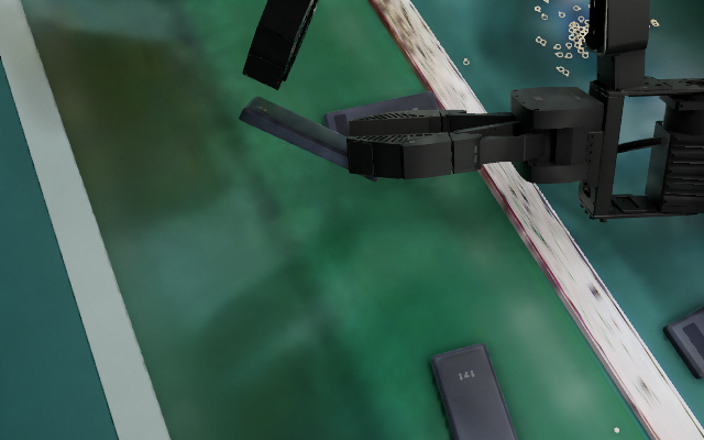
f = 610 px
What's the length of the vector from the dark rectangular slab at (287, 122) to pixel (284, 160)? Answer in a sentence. In the real scene, the dark rectangular slab at (287, 122) and pixel (284, 160) are separated by 14.9 cm, point to point.
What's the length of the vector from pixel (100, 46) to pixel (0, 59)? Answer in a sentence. In the real scene, pixel (100, 46) and pixel (0, 59) are separated by 11.1 cm, point to point.
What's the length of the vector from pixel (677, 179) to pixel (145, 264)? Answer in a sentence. In the real scene, pixel (677, 179) and pixel (145, 264) are separated by 45.4 cm, point to point.
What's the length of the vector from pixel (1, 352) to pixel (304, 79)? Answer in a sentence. In the real scene, pixel (1, 352) and pixel (304, 79) are separated by 38.6 cm, point to point.
